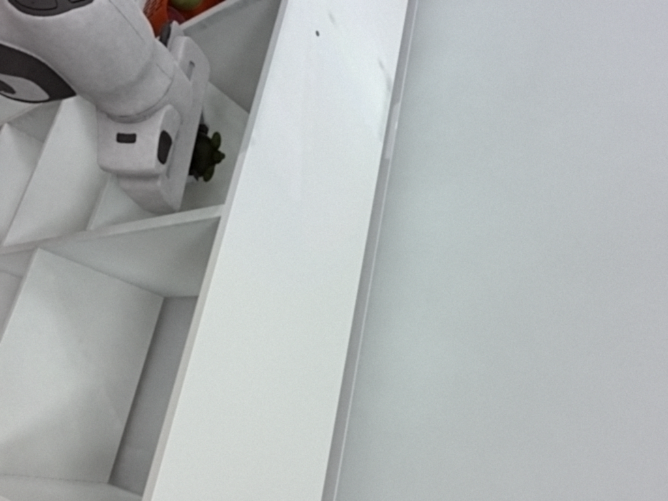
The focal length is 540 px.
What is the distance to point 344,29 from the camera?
2.010ft

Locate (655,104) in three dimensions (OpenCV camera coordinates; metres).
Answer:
(0.300, -0.137, 0.503)

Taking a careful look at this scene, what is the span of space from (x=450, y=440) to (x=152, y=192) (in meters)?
0.38

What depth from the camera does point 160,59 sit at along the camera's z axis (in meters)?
0.50

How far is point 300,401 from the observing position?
1.664 feet

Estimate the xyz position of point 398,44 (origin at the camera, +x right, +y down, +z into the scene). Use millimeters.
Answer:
(86, -271, 710)

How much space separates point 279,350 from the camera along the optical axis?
0.49 meters

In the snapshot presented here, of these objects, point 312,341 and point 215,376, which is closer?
point 215,376

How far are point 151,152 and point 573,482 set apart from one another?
0.47 m

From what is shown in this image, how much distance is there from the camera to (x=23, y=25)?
0.41m

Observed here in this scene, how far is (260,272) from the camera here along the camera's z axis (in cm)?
47.9

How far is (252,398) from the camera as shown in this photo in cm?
46.0

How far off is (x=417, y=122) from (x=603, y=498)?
0.45 metres

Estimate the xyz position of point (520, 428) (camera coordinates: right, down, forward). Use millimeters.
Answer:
(160, 153, 463)

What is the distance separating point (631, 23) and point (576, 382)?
0.37m

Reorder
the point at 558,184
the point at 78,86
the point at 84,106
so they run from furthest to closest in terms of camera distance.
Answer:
the point at 84,106 → the point at 558,184 → the point at 78,86

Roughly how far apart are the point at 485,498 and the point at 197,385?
0.855ft

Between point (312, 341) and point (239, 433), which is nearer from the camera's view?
point (239, 433)

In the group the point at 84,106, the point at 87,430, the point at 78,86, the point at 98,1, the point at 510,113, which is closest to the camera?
the point at 98,1

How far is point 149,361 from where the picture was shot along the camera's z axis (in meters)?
0.81

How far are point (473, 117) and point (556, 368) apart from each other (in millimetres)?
303

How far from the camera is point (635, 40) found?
54.0 cm

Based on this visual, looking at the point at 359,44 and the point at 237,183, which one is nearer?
the point at 237,183
